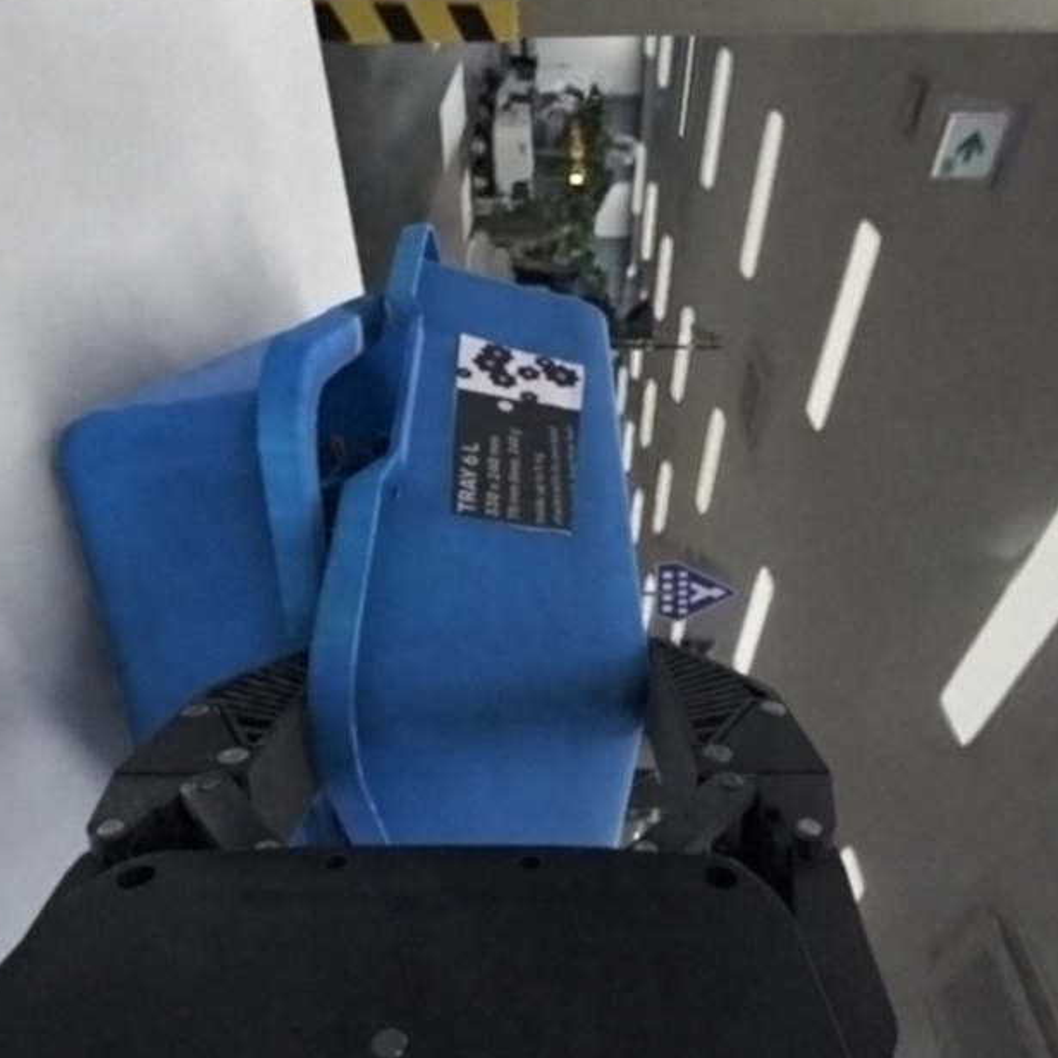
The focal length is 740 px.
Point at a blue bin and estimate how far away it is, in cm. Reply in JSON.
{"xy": [455, 611], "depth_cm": 18.6}
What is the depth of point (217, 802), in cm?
12.1
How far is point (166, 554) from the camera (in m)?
0.209
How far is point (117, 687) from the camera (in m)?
0.235
